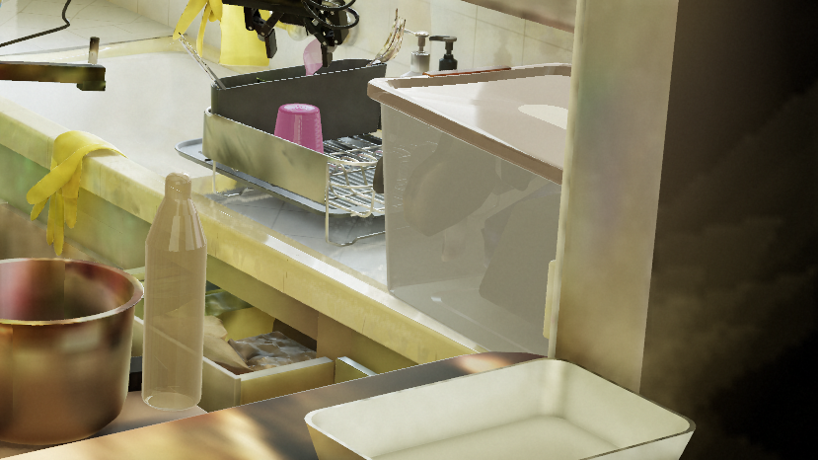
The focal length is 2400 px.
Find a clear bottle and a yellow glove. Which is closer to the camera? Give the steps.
Clear bottle: at (175, 370), depth ~ 256.0 cm
Yellow glove: at (67, 187), depth ~ 352.3 cm
Depths: 256.0 < 352.3
Closer: clear bottle
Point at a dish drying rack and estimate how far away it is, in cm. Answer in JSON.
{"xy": [301, 179], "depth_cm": 319.5}
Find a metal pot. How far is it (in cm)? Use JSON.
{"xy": [24, 336], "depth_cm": 239.7}
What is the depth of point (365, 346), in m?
3.02
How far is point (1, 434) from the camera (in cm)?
245.1
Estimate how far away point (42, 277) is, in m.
2.58
